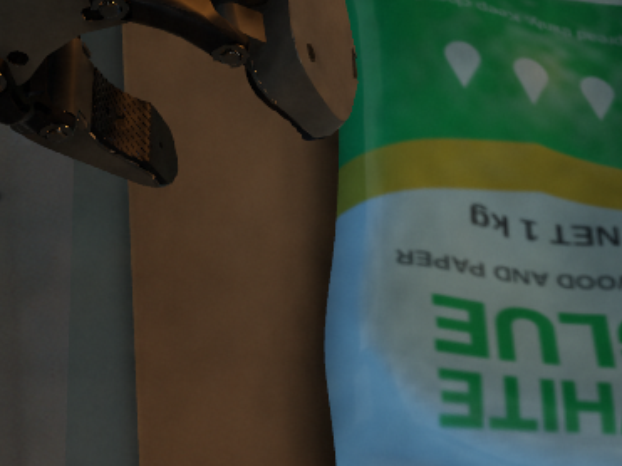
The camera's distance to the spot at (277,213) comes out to 56.7 centimeters.
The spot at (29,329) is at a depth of 54.4 centimeters.
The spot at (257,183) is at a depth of 57.3 centimeters.
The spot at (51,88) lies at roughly 45.1 centimeters from the camera.
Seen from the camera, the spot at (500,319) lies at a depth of 50.9 centimeters.
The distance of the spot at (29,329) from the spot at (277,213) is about 9.0 centimeters.
